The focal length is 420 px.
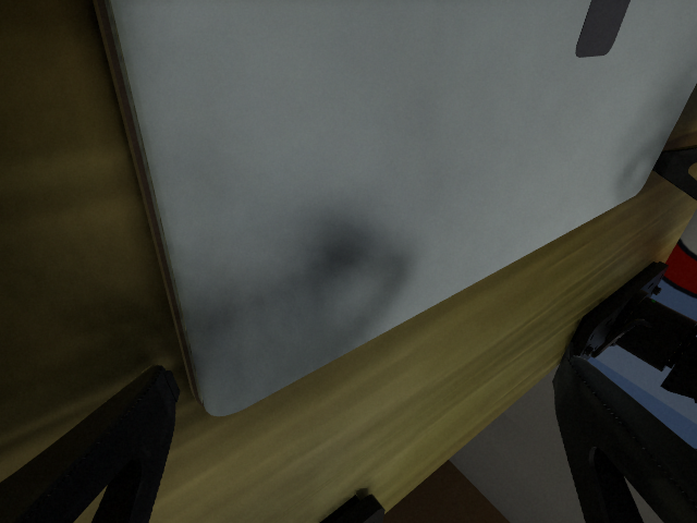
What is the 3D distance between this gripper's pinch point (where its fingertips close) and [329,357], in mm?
42

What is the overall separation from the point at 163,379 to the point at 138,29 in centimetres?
7.3

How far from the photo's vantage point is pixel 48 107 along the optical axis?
2.94 inches

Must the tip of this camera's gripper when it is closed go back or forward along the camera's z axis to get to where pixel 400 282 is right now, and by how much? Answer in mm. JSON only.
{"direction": "forward", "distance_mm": 42}

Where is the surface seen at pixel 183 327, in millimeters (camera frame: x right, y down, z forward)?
(-40, 16, 105)

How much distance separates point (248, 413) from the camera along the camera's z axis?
14.9cm

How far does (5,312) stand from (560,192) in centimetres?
19.9

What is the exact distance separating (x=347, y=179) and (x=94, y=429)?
0.073m

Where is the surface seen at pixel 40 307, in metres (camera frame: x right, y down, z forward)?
(-0.062, 0.009, 0.090)

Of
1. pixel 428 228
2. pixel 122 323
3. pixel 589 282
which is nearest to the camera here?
pixel 122 323

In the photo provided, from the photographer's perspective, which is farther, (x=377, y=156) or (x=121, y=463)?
(x=377, y=156)

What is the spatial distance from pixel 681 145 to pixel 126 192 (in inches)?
15.68

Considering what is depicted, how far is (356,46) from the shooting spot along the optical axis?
8.8 cm

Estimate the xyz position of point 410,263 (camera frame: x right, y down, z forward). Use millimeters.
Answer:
(21, 1, 142)

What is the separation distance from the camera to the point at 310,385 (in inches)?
6.45

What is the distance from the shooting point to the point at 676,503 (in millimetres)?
61

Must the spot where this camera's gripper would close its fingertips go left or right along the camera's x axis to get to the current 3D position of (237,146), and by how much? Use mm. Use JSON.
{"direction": "left", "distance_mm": 26}

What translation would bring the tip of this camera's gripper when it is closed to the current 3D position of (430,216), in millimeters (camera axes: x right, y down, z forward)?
(22, -43, 33)

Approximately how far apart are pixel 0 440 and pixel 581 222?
0.256 meters

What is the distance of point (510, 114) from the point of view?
134 millimetres

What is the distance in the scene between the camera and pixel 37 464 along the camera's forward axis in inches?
2.83

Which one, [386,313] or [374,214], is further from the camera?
[386,313]

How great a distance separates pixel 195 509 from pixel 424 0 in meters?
0.177

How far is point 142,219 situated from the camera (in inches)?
3.68

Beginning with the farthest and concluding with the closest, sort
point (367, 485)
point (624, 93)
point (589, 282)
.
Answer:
point (589, 282) > point (367, 485) > point (624, 93)

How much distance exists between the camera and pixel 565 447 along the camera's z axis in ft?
0.313
